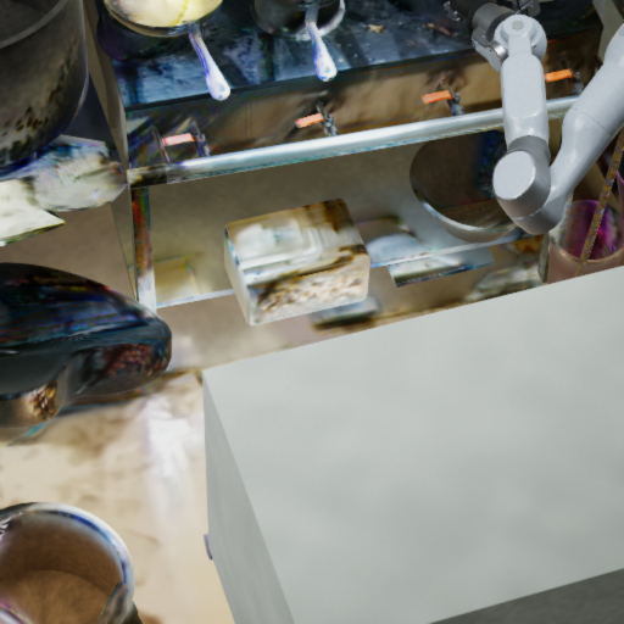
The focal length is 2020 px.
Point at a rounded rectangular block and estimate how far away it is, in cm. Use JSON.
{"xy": [288, 256], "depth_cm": 420.7}
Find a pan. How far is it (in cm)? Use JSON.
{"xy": [328, 71], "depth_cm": 370.0}
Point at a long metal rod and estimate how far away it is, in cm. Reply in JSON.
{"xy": [191, 170], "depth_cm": 377.7}
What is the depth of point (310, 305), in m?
4.271
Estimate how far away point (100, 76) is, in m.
4.445
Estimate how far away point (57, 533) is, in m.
3.838
